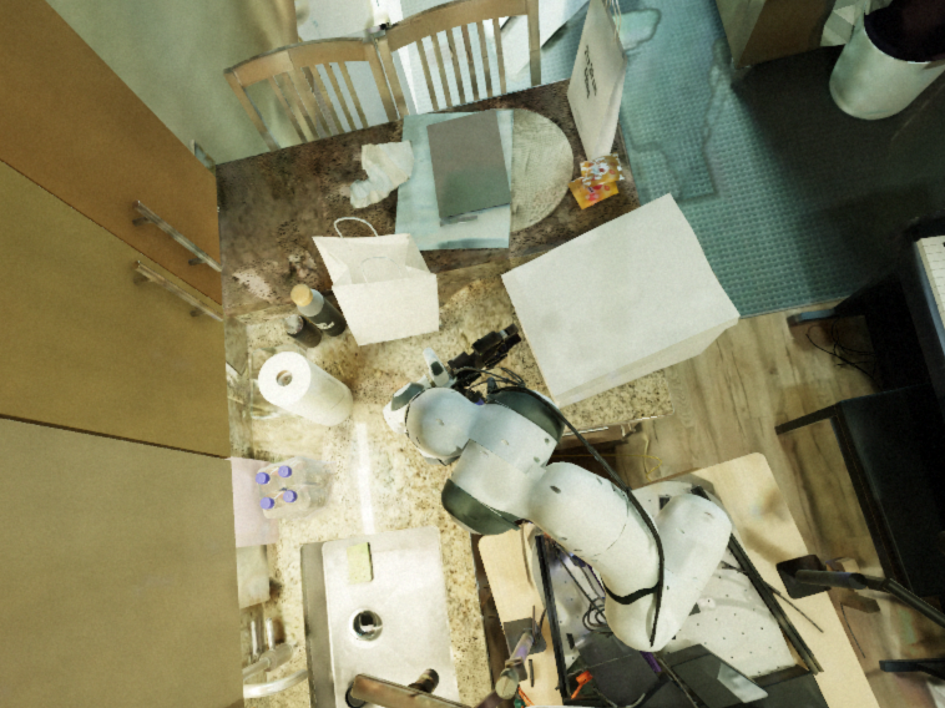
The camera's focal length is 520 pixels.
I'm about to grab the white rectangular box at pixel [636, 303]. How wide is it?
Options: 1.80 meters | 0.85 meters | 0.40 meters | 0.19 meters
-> 0.40 meters
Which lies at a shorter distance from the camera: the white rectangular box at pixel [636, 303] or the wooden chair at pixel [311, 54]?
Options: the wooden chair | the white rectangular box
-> the white rectangular box
